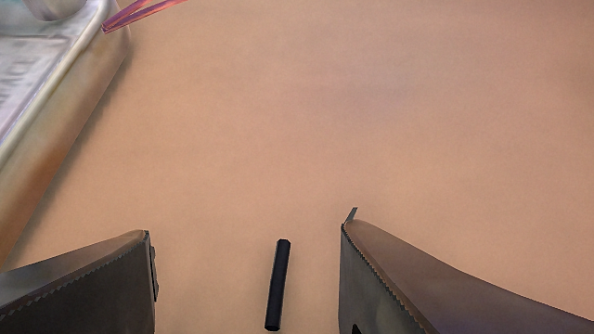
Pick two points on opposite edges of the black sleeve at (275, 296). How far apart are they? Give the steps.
Real size ≈ 1.8 cm
Edges: (271, 331), (283, 239)
Size in pixels = √((283 - 271)² + (331 - 239)²) = 93 px
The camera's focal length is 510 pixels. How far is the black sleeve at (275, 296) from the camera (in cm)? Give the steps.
Depth = focal length · real size / size in pixels = 510 · 1.8 / 93 = 9.9 cm
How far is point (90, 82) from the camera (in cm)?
13.4
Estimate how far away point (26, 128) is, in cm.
11.3
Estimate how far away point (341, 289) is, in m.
0.08
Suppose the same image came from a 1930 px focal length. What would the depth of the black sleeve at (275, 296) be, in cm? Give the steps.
Depth = focal length · real size / size in pixels = 1930 · 1.8 / 93 = 37.4 cm
